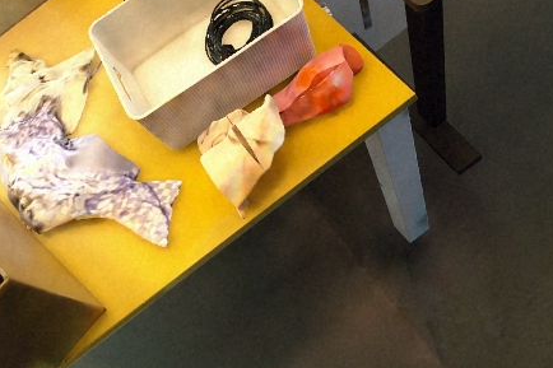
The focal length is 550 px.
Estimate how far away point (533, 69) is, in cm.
182.9
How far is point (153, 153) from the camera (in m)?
1.17
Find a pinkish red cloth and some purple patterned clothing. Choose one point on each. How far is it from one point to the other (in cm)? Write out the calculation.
Pinkish red cloth: at (337, 68), depth ≈ 101.6 cm
Purple patterned clothing: at (64, 168), depth ≈ 115.7 cm
Offset across the image ≈ 58.4 cm
Depth offset = 115.7 − 101.6 = 14.1 cm
Distance = √(offset across the image² + depth offset²) = √(58.4² + 14.1²) = 60.1 cm
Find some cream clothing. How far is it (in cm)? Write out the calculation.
Position in the image: (229, 152)
Opposite edges: (211, 180), (283, 135)
Size in the image = √((283 − 211)² + (180 − 135)²) = 85 px
True size ≈ 15.2 cm
Distance = focal length × true size / size in the image = 550 × 15.2 / 85 = 98.4 cm
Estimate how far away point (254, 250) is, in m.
1.88
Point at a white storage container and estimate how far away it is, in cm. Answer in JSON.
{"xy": [173, 65], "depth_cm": 123.9}
